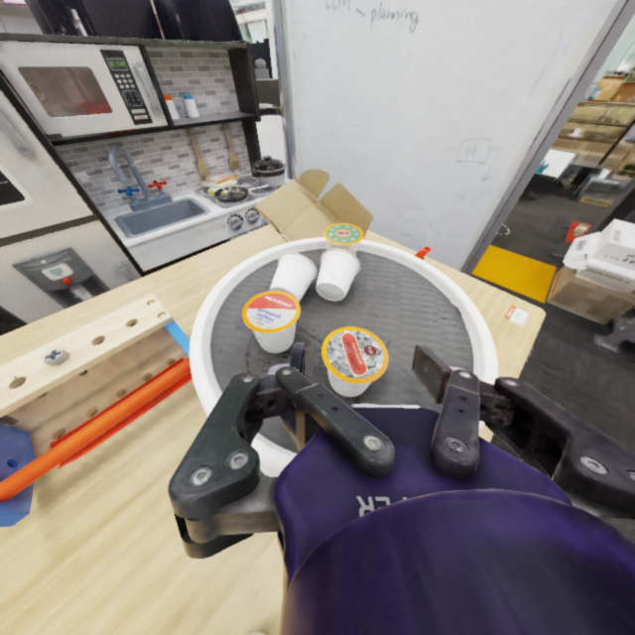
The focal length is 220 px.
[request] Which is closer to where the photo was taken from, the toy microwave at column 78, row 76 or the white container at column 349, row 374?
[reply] The white container sits closer.
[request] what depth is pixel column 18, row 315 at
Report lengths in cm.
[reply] Approximately 55.8 centimetres.
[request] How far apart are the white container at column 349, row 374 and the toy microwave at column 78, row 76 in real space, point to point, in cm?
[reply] ~91.4 centimetres
